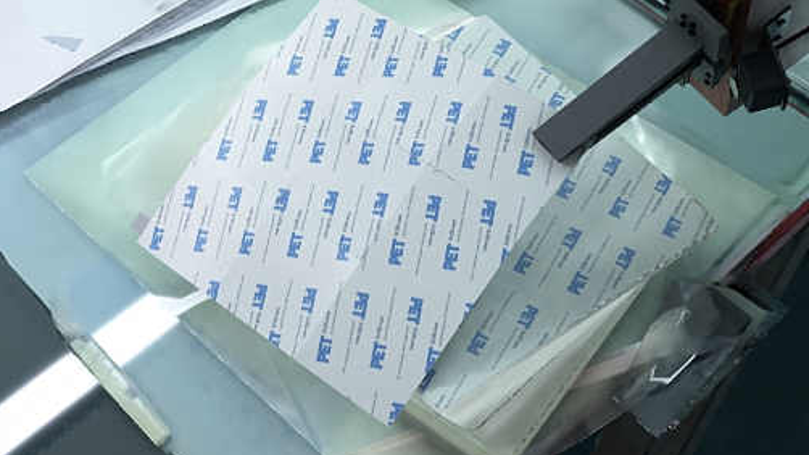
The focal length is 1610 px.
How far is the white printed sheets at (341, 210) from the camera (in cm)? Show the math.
Real size ≈ 18.1 cm
Edges: (256, 331), (455, 51)
Apparent size = sqrt((455 - 256)^2 + (331 - 51)^2) = 344 px
Distance = focal length * real size / apparent size = 1610 * 18.1 / 344 = 84.7 cm
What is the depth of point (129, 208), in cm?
94.3
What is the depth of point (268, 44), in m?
1.031
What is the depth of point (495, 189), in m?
0.809
